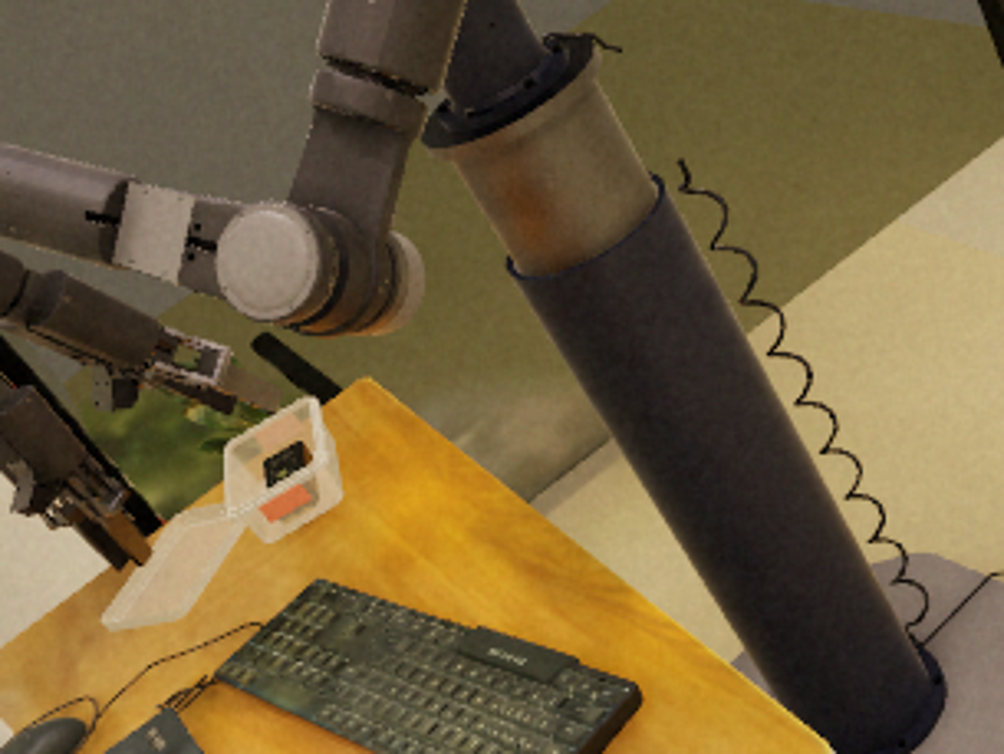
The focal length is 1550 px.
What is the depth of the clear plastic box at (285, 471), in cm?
160.0
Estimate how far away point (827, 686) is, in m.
1.80
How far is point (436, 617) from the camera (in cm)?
123.1
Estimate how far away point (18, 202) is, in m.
0.96
